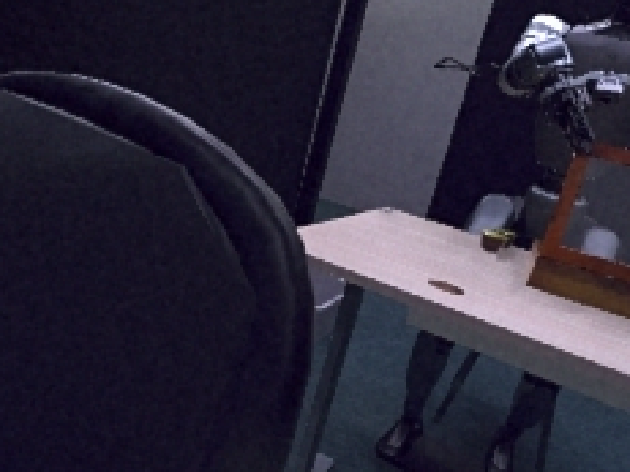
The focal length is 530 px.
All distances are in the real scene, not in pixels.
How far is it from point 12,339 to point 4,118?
15.6cm

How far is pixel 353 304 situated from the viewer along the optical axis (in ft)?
3.19

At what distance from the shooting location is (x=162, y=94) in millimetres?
1614

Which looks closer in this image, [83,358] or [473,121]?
[83,358]

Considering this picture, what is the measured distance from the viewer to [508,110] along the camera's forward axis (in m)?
2.47

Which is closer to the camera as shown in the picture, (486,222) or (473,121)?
(486,222)

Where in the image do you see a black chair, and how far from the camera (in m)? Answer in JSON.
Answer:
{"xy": [96, 336], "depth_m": 0.160}

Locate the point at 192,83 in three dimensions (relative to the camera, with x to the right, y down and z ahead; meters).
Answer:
(-0.414, -0.505, 1.730)

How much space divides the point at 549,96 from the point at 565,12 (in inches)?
69.24

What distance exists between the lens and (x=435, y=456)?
4.577 feet

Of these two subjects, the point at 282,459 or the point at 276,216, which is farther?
the point at 276,216

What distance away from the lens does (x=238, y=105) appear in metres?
2.06

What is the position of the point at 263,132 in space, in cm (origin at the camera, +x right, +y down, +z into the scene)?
(-23.8, -45.3, 230.8)

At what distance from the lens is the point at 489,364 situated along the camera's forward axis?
7.033ft

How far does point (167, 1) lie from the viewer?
1503mm

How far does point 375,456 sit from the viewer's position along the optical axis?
53.38 inches

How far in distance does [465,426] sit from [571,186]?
1028 mm

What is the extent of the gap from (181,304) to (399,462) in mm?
1324
